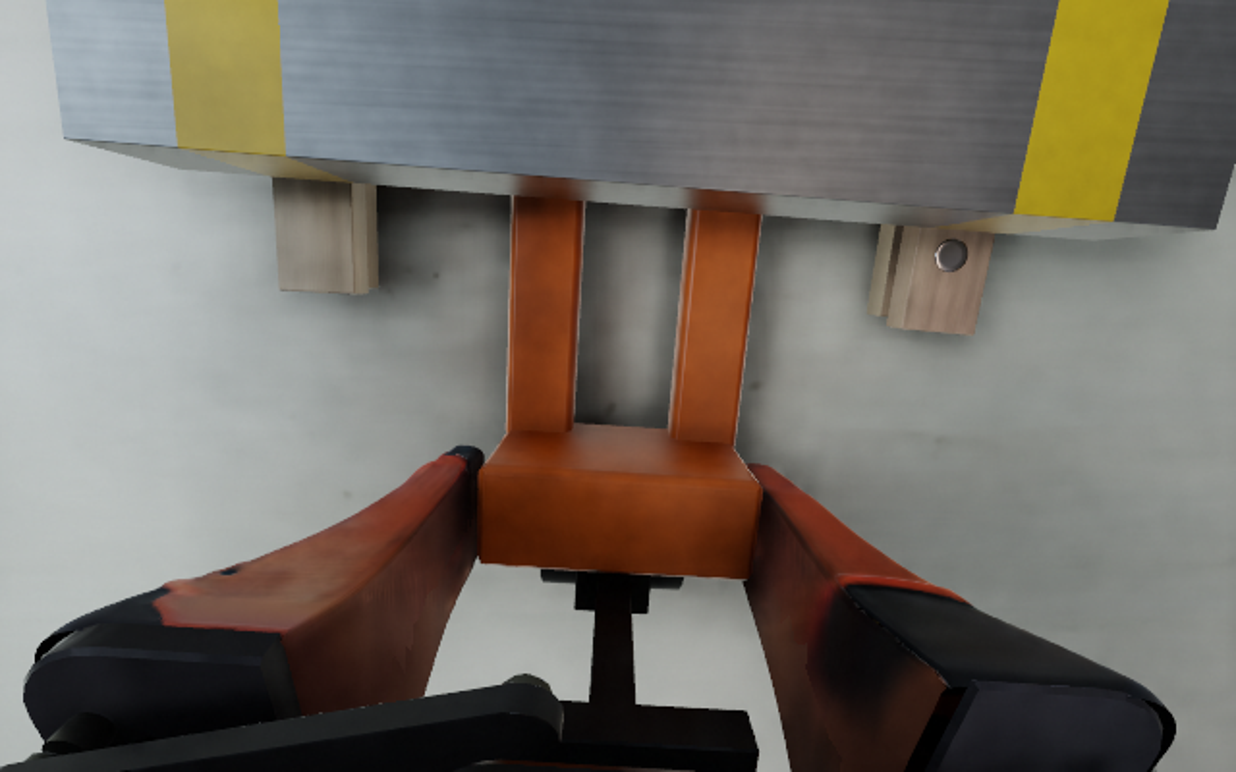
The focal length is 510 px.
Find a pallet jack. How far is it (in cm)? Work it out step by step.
Location: (649, 489)
Edge pixels: (479, 481), (760, 485)
Span in the image = √((760 - 479)² + (485 - 481)²) = 281 px
Physical span ≈ 5.4 cm
Depth = focal length · physical span / span in the image = 510 · 5.4 / 281 = 9.8 cm
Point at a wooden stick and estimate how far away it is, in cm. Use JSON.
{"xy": [943, 303], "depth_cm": 11.9}
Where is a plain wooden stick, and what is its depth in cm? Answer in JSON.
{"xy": [335, 265], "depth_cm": 11.5}
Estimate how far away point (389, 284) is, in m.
0.13
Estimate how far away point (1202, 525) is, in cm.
14.7
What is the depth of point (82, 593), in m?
0.15
